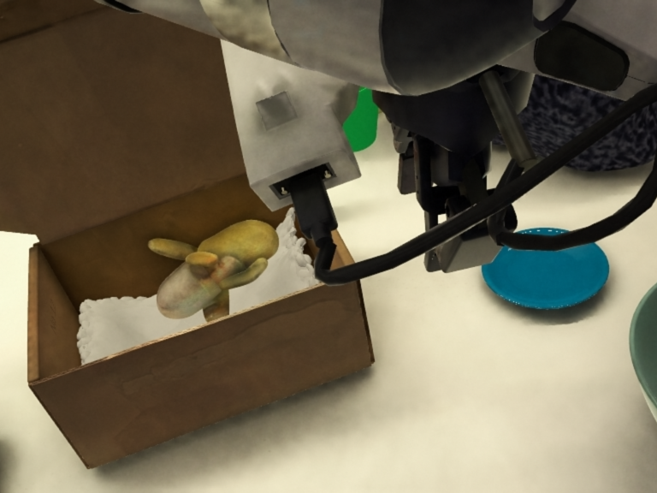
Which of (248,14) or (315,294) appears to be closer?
(248,14)

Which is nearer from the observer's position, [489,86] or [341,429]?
[489,86]

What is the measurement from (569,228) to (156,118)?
371 mm

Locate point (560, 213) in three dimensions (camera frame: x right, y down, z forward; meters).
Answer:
(0.211, -0.030, 0.646)

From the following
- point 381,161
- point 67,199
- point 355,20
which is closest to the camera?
point 355,20

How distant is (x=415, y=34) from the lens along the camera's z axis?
0.448ft

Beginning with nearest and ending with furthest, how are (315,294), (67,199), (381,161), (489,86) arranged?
(489,86)
(315,294)
(67,199)
(381,161)

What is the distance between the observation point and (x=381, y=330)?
581mm

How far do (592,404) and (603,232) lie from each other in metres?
0.34

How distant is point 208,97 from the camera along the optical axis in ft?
1.81

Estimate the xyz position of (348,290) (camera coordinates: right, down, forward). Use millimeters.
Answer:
(14, 31, 485)

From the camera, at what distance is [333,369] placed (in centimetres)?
53.3

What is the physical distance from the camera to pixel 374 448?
50.3 centimetres

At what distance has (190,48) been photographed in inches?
20.92

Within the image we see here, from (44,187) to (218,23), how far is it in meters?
0.44

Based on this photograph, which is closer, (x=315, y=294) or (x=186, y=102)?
(x=315, y=294)

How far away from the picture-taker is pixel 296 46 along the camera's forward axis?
0.15 metres

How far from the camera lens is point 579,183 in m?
0.67

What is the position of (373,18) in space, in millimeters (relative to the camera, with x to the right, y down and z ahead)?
(8, -43, 133)

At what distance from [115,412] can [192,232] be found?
180mm

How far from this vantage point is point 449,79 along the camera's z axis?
0.16 metres

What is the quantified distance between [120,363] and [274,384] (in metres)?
0.12

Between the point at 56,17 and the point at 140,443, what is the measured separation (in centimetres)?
32.2
